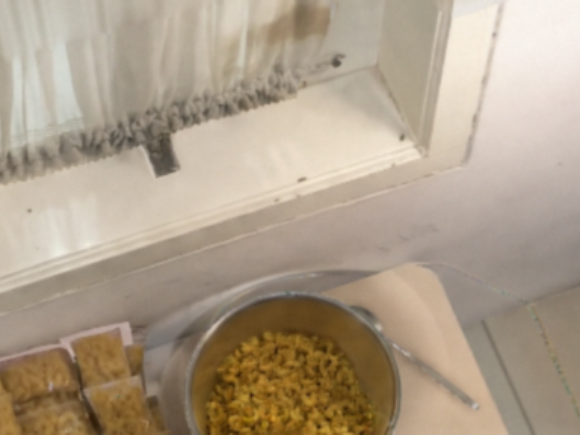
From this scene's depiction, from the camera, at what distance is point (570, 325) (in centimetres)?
260.3

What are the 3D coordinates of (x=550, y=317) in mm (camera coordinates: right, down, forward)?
(301, 116, 2607)

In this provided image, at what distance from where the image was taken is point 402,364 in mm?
2318

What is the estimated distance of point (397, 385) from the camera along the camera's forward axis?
218.4 cm

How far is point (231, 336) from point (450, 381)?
23.8cm

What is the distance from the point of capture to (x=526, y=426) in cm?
254.9

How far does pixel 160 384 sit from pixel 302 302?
18.4cm

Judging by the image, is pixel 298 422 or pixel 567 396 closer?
pixel 298 422

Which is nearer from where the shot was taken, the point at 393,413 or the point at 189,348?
the point at 393,413

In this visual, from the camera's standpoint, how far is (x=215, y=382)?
226.2 centimetres

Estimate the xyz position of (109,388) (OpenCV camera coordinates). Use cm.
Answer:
(-17.2, 16.4, 216.0)

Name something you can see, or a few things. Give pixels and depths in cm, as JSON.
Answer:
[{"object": "silver spoon", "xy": [425, 367], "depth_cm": 230.9}, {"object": "stainless steel bowl", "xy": [370, 372], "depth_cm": 224.8}, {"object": "pasta packet", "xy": [129, 405], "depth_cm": 215.4}]

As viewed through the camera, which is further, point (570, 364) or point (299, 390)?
point (570, 364)

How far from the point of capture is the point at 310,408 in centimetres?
226.2

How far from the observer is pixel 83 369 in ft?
7.156

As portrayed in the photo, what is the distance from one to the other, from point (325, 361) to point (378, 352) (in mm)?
78

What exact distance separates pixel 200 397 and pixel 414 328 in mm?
252

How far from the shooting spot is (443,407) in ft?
7.541
